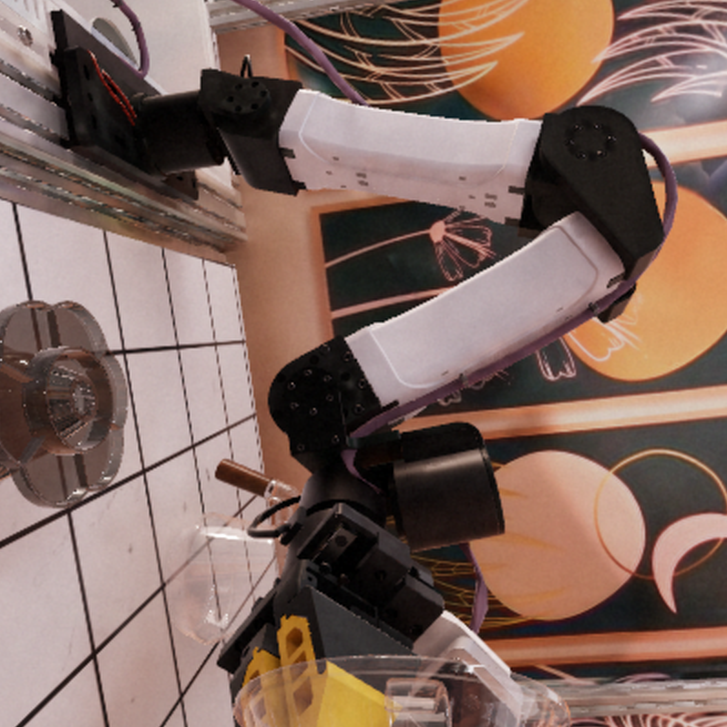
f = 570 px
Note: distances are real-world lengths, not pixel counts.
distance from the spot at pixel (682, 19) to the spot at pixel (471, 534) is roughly 77.6 centimeters
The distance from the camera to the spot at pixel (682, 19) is 75.0 centimeters.
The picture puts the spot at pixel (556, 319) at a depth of 37.6 centimeters.
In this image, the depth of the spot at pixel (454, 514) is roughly 32.3 centimeters.
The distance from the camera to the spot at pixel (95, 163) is 46.3 centimeters.
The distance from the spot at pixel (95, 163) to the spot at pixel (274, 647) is 39.9 centimeters.
